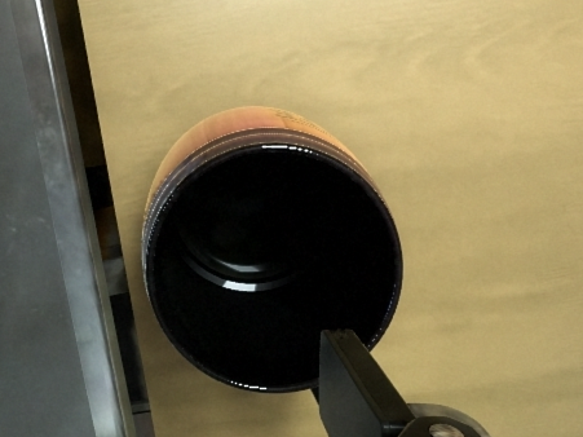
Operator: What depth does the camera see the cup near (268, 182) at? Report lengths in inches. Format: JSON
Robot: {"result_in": 11.9}
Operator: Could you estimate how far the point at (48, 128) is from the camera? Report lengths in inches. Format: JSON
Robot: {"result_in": 11.3}
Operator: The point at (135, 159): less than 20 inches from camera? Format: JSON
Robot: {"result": true}
